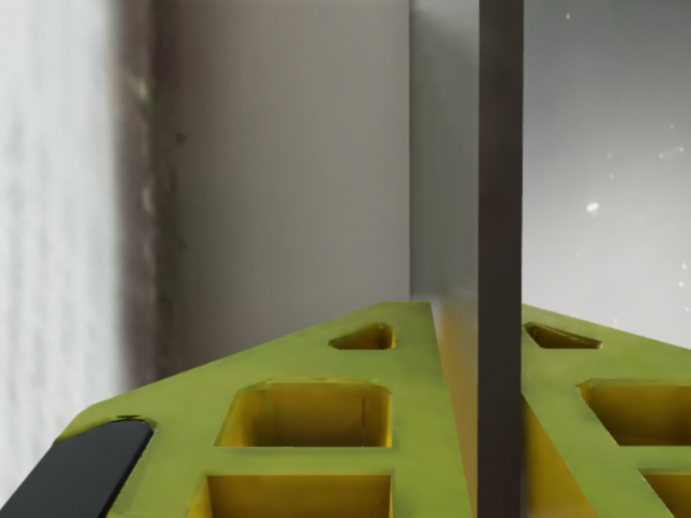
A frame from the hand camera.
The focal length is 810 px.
<question>What's the z-distance of pixel x=240, y=261 from the camera? Report lengths in cm.</question>
<answer>11.3</answer>
<question>At what distance from the camera does pixel x=666, y=124 appear? Report lengths in cm.</question>
<answer>32.3</answer>
<question>Which is farther out, pixel x=7, y=270 or pixel x=579, y=372?</question>
<answer>pixel x=7, y=270</answer>
<question>Pixel x=633, y=114 closer than pixel x=383, y=266? Write 1 for yes and 0 for no.</question>
<answer>0</answer>
<question>Find out if pixel x=55, y=304 is farther than 5cm from the camera
Write 1 for yes and 0 for no.</question>
<answer>1</answer>
<question>Please estimate how far pixel x=7, y=270 lies from pixel x=240, y=261. Report lengths in cm.</question>
<answer>3.6</answer>
